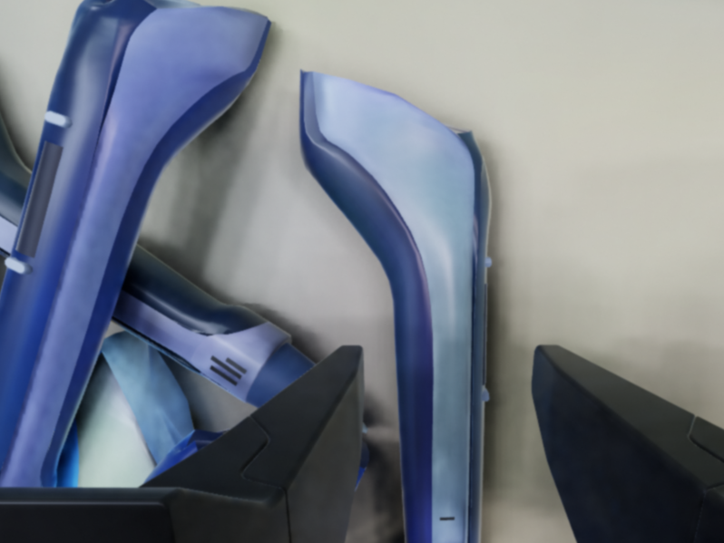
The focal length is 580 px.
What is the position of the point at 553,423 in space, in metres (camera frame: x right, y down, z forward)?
(0.032, 0.025, 0.093)

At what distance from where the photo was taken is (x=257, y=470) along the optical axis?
6.2cm

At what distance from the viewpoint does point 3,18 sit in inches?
7.52

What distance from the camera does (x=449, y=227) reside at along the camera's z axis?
0.14 m

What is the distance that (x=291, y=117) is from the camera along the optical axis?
168 mm

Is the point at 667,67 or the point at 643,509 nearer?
the point at 643,509

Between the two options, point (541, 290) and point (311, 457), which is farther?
point (541, 290)

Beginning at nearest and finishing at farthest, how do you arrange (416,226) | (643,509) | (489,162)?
1. (643,509)
2. (416,226)
3. (489,162)

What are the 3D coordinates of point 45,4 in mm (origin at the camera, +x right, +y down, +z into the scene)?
(-100, -84, 187)

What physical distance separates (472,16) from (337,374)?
0.369 feet

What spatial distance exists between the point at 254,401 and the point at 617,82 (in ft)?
0.42

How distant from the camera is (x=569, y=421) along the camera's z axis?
8.7 cm

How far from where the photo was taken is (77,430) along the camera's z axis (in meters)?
0.16

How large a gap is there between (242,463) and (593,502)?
0.05 meters

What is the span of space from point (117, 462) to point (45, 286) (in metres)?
0.05

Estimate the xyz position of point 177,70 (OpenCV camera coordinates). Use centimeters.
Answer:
(-4.4, -4.8, 14.0)

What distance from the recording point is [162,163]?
147 millimetres

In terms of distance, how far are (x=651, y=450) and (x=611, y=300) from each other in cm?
9.2

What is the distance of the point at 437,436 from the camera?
0.14 m

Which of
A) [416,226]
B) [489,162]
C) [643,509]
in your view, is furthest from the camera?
[489,162]

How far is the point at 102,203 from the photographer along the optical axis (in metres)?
0.14

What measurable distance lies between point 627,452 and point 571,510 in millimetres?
23
